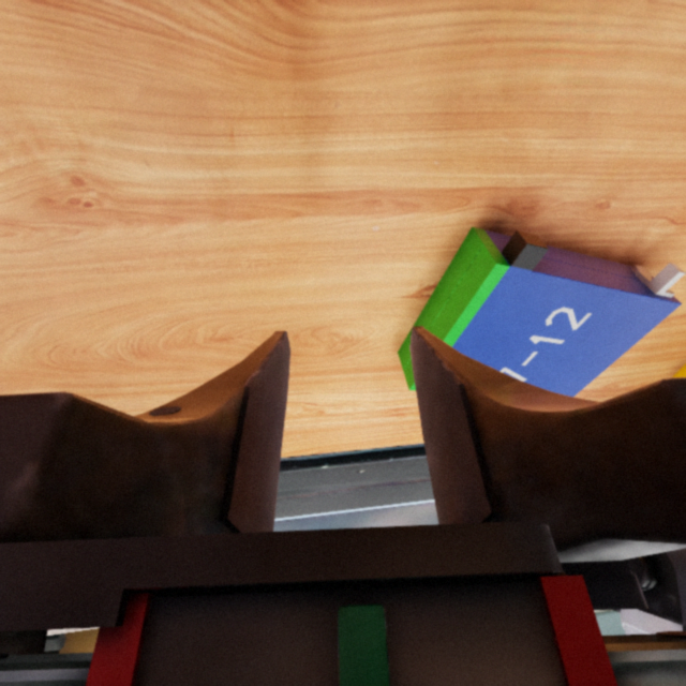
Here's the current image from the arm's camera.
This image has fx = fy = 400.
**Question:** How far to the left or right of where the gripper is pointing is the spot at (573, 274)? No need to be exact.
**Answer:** About 13 cm to the right.

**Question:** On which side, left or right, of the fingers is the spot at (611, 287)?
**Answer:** Going by the photo, right.

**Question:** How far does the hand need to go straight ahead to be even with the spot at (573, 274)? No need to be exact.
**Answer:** 7 cm more.

